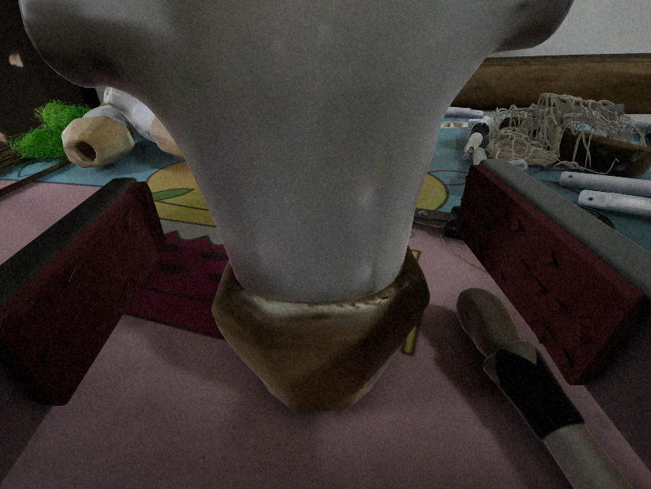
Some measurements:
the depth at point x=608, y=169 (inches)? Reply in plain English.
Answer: In camera coordinates, point x=608, y=169 has a depth of 8 inches.
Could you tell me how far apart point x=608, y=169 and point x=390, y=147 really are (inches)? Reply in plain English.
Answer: Taking depth into account, point x=608, y=169 and point x=390, y=147 are 9 inches apart.
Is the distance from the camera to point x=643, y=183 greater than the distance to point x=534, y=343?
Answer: yes
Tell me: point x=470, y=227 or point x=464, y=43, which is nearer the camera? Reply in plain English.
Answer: In the comparison between point x=470, y=227 and point x=464, y=43, the closer to the camera is point x=464, y=43.
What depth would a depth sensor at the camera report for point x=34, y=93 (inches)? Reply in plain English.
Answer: From the viewpoint of this photo, point x=34, y=93 is 17 inches away.
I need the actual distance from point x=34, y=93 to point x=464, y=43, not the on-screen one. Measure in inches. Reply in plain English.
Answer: Taking depth into account, point x=34, y=93 and point x=464, y=43 are 25 inches apart.
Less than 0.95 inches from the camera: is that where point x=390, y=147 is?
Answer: no
